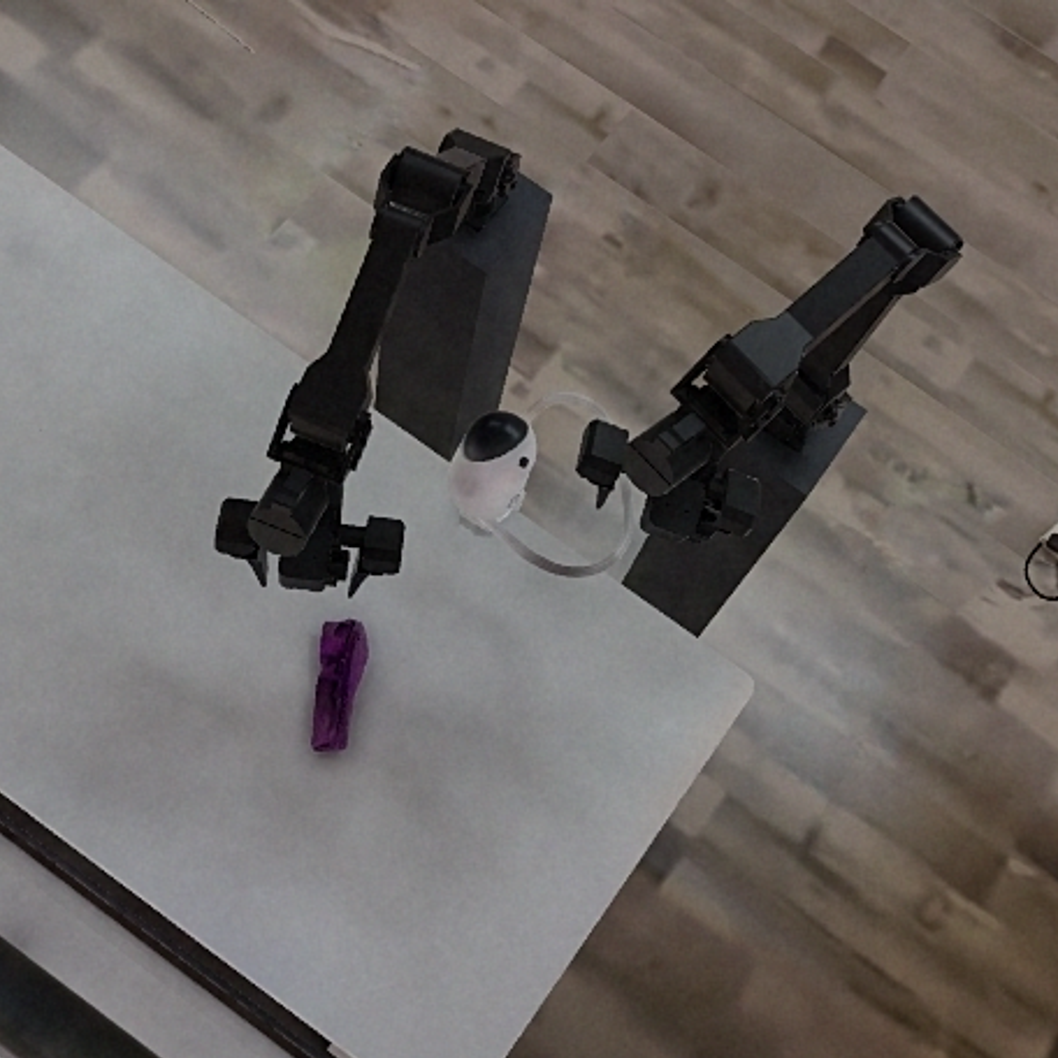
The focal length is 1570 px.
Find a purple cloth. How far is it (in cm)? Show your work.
Location: (330, 694)
Edges: (334, 751), (347, 619)
Span in pixels = sqrt((347 - 334)^2 + (751 - 619)^2) = 133 px
Physical span ≈ 14.6 cm
Depth = focal length * physical span / span in pixels = 1570 * 14.6 / 133 = 172.3 cm
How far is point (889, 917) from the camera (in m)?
2.555
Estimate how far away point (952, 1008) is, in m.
2.520
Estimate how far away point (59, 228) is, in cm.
190.4
